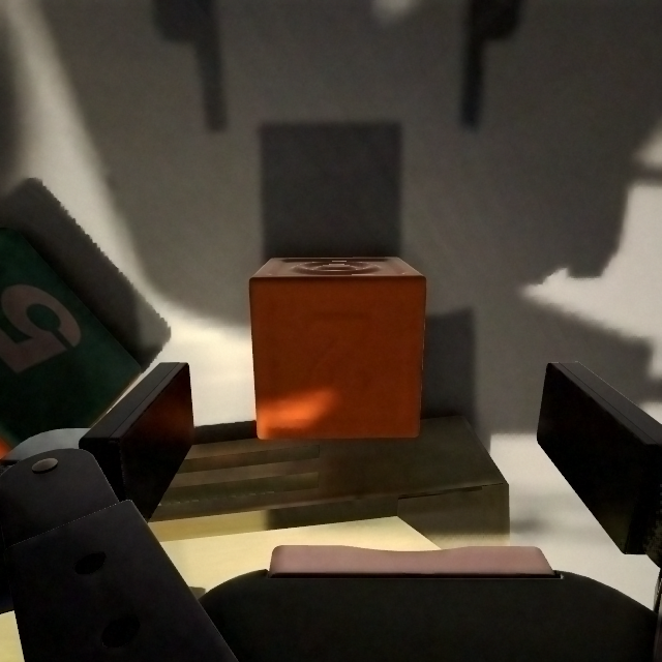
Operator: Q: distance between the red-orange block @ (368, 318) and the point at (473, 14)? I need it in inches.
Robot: roughly 4.7 inches
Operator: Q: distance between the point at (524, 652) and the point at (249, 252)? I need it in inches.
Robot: roughly 6.5 inches
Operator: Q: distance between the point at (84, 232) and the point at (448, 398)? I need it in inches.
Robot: roughly 6.6 inches
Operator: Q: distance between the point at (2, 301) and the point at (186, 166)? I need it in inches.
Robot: roughly 3.1 inches
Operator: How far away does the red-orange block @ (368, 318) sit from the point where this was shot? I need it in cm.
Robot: roughly 13.7 centimetres
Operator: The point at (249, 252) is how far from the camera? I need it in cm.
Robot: roughly 18.4 centimetres
